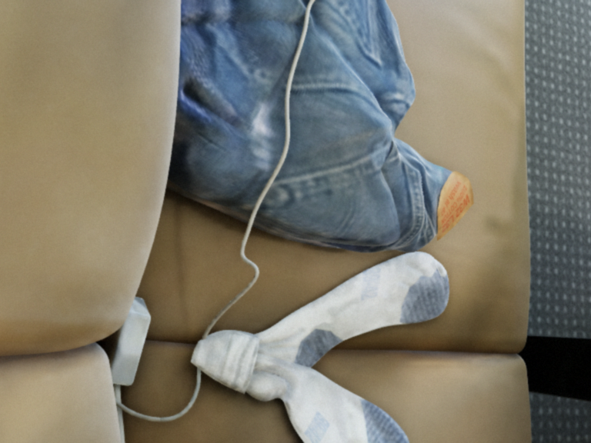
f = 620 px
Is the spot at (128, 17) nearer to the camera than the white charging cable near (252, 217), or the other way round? spot at (128, 17)
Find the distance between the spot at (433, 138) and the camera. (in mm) 703
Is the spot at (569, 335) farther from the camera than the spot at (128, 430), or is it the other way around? spot at (569, 335)
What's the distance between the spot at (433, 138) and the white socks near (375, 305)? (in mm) 201
